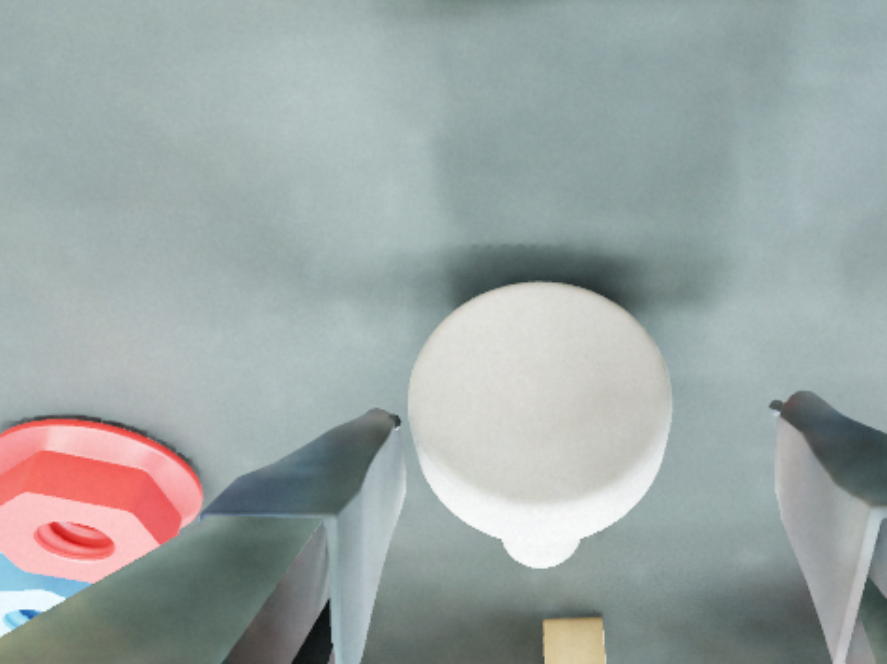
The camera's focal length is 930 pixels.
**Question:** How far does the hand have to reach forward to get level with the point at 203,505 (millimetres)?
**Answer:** About 31 millimetres.

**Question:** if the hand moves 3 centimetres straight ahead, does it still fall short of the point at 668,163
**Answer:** No.

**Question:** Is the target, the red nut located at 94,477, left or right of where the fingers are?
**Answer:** Left.

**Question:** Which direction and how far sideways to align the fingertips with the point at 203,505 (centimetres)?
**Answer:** Left by 6.8 centimetres.

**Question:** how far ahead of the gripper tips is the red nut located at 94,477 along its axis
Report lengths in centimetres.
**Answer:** About 1.8 centimetres.

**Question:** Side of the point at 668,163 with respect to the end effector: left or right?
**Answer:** Right.

